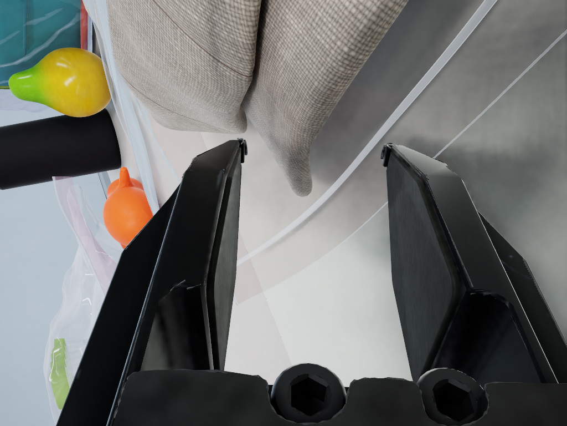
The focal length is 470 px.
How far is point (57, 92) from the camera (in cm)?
43.0
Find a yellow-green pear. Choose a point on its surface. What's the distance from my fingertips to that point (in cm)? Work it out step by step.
Where the fingertips would meet: pixel (313, 150), depth ≈ 10.8 cm
Yellow-green pear: pixel (81, 75), depth ≈ 42.5 cm
Ahead = object depth - fingertip depth = 42.5 - 10.8 = 31.7 cm
Right of the fingertips ≈ -19.0 cm
Down from the fingertips ≈ -11.0 cm
Distance = sqrt(ahead^2 + right^2 + down^2) = sqrt(31.7^2 + (-19.0)^2 + (-11.0)^2) = 38.6 cm
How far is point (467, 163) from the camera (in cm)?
10.5
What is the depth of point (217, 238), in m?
0.066
